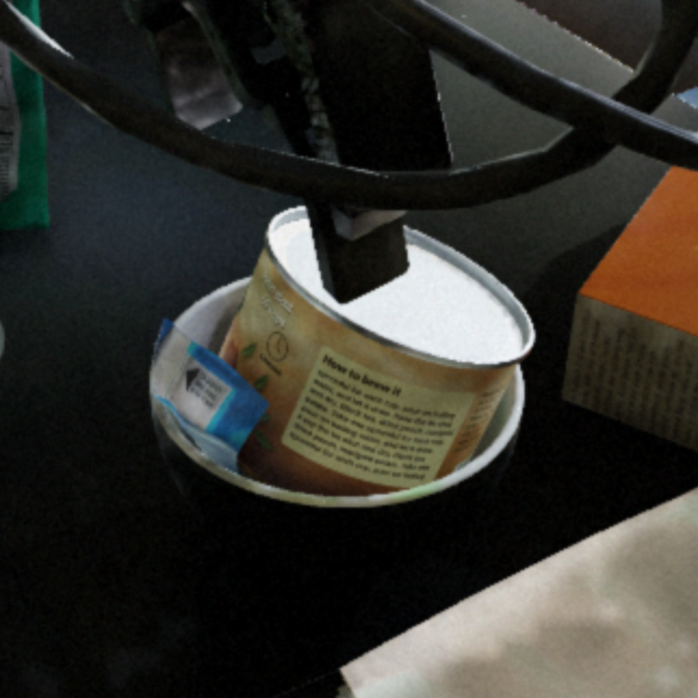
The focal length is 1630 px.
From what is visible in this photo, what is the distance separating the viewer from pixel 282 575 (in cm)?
52.9

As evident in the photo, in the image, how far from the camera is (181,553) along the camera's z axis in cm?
53.4

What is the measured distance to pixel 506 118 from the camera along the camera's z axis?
2.495 ft

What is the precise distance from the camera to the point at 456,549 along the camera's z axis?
54.2 cm

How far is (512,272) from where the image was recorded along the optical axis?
665 mm

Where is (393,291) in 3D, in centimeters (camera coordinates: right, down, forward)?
(1.3, -1.8, 49.3)

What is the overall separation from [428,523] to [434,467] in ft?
0.060

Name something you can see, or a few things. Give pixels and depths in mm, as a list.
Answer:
- dark bowl (382, 530): 469 mm

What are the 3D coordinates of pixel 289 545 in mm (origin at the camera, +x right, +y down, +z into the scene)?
(-18, 56, 475)

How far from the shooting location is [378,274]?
412 millimetres

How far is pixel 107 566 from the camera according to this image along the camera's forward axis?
1.731ft

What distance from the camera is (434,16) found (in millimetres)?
194
